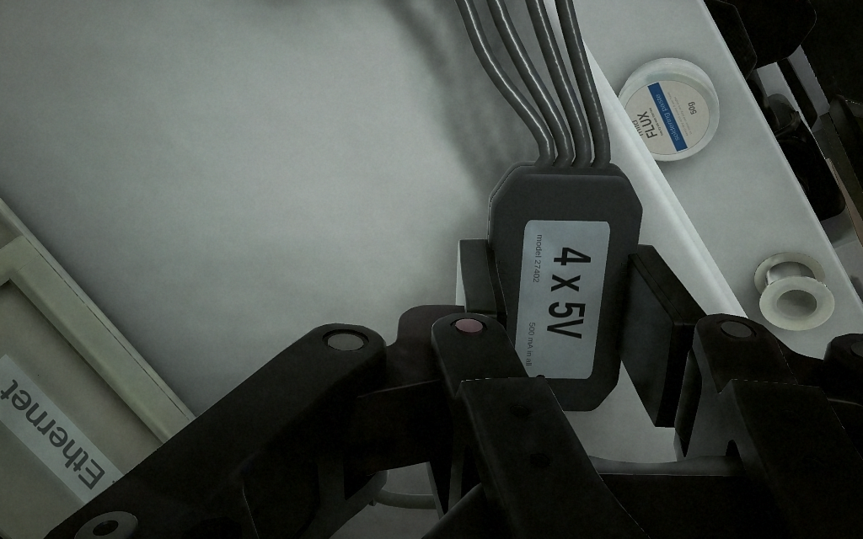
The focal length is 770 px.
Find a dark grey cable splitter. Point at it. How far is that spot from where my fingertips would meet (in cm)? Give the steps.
Where the fingertips would meet: pixel (552, 284), depth ~ 16.8 cm
Dark grey cable splitter: pixel (558, 262), depth ~ 15.5 cm
Ahead = object depth - fingertip depth = 15.5 - 16.8 = -1.3 cm
Right of the fingertips ~ -0.1 cm
Down from the fingertips ~ -0.5 cm
Total distance = sqrt(ahead**2 + right**2 + down**2) = sqrt((-1.3)**2 + (-0.1)**2 + (-0.5)**2) = 1.4 cm
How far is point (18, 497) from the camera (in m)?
0.166
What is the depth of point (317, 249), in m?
0.213
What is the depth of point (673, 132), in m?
0.462
